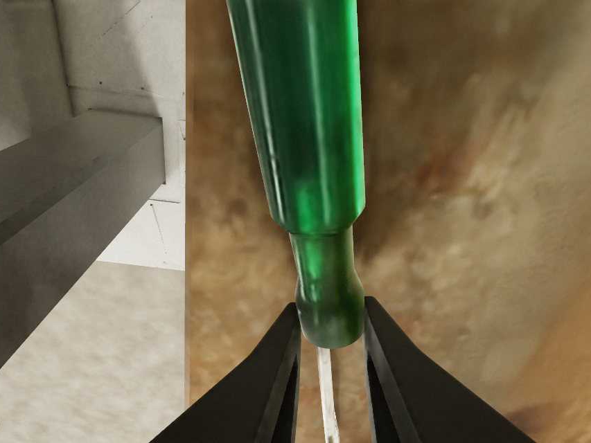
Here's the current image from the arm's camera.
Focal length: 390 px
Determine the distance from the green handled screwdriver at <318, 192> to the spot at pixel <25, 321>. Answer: about 391 mm
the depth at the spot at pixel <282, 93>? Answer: about 69 mm
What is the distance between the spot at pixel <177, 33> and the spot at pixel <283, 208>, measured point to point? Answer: about 592 mm
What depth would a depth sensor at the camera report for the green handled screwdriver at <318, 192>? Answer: about 78 mm
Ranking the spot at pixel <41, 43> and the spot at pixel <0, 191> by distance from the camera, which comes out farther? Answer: the spot at pixel <41, 43>
